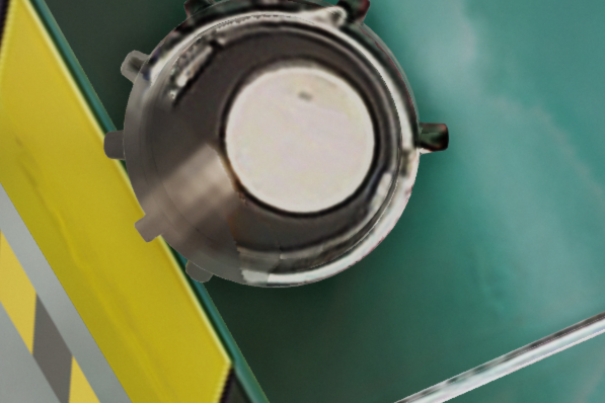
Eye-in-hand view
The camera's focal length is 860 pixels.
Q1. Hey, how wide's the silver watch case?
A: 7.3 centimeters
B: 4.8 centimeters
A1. B

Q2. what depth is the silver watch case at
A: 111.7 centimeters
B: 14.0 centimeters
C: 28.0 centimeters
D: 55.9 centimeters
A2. B

